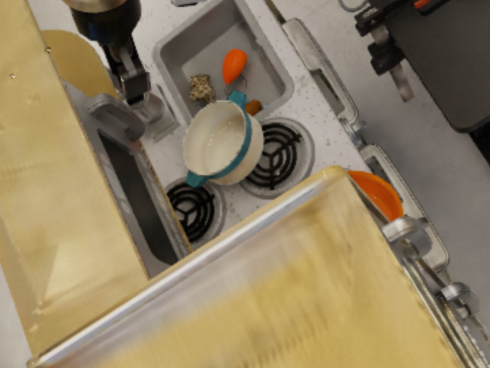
[INFO] the white pot at (219, 139) est. width: 0.13 meters.
[INFO] distance from camera to the white pot at (219, 139): 1.30 meters.
